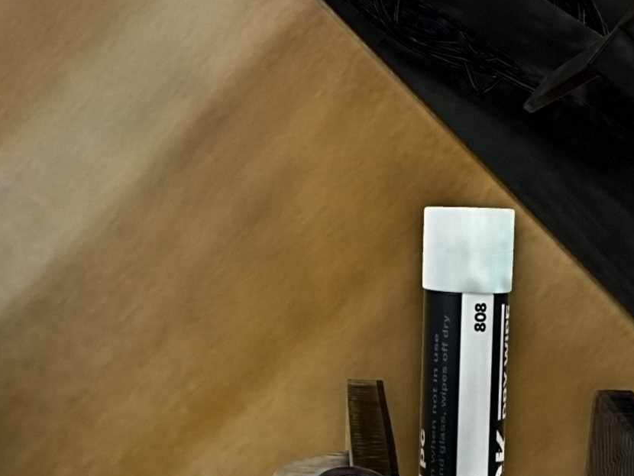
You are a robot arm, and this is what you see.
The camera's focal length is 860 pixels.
the depth at the white marker at 463,449? Tell me briefly.

I'd say 0.170 metres.

how far the spot at pixel 235,86 from the white marker at 463,449
Tell me briefly.

Best guess: 0.090 metres.

Estimate how far from the lens the spot at pixel 235,86 is. Tell me briefly.

0.187 metres.

From where this photo was taken, how far away is the spot at pixel 54,205? Tell me briefly.

Looks like 0.189 metres.

From this vantage point, how far off is the spot at pixel 40,329? Tell me briefly.

0.189 metres, roughly.

How far back from the lens is the spot at pixel 470,250? Tell me briefly.

That's 0.168 metres.

Between the spot at pixel 542,381 and the spot at pixel 470,250, how far is it? Tell me briefly.

Close to 0.039 metres.

How far off is the spot at pixel 302,217 from whoever took this picture? Tell me briefly.

The depth is 0.188 metres.

